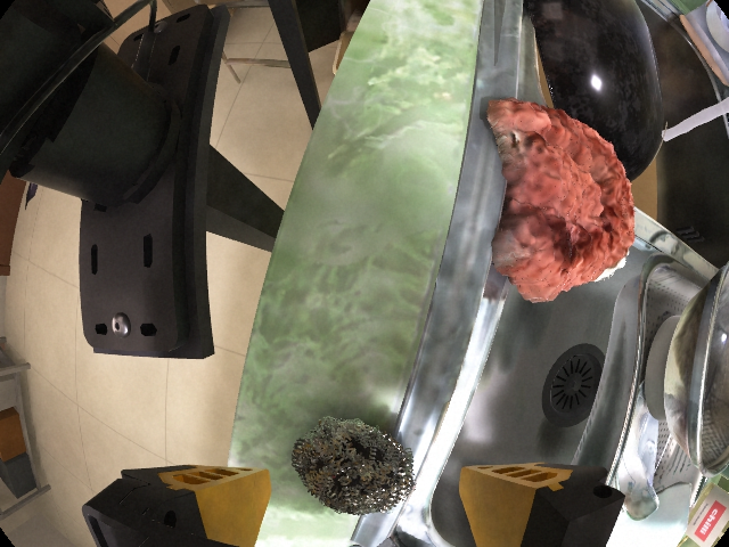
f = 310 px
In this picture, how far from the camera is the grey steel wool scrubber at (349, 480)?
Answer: About 10.3 centimeters
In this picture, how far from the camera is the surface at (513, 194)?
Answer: About 13.2 centimeters
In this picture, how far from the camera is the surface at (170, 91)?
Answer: About 11.4 centimeters
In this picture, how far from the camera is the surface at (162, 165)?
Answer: About 10.9 centimeters
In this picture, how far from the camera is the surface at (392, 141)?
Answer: About 14.3 centimeters
